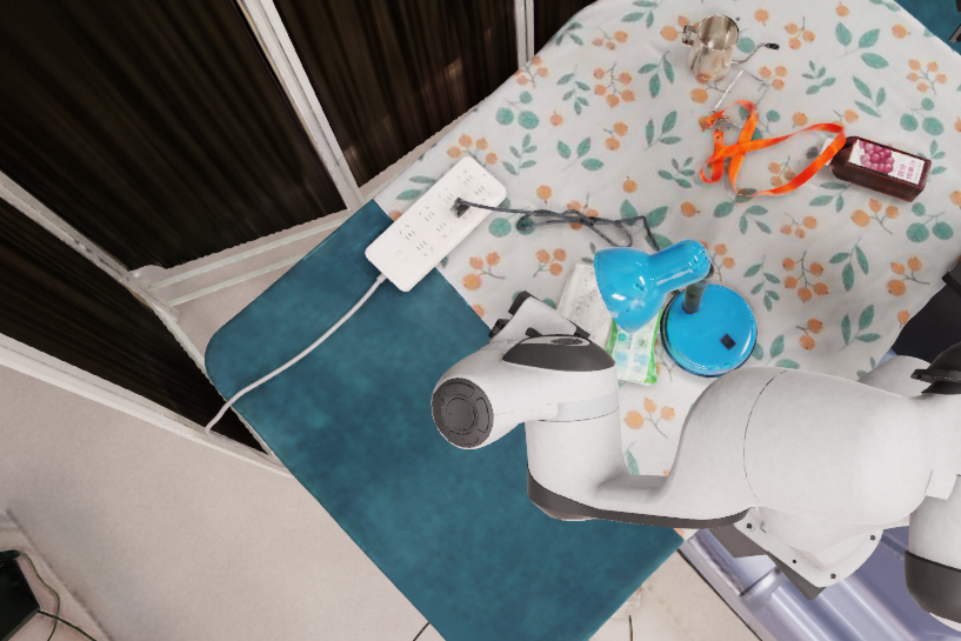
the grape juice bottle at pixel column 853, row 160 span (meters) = 0.14
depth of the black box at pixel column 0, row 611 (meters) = 1.96
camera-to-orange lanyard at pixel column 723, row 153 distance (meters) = 1.45
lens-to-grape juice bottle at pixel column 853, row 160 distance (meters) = 1.40
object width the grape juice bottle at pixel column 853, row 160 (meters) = 0.07
